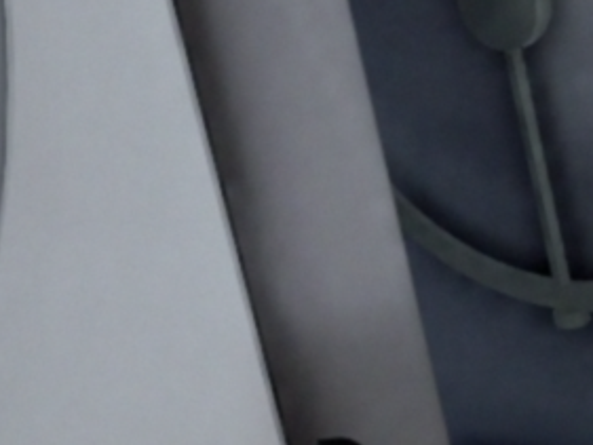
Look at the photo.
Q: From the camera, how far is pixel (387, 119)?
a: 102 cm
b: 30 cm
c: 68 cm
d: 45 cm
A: d: 45 cm
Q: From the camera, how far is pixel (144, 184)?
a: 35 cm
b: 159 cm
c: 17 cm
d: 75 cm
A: c: 17 cm
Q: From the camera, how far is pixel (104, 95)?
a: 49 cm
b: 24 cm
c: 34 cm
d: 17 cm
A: d: 17 cm
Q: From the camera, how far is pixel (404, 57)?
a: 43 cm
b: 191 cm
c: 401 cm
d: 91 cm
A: a: 43 cm
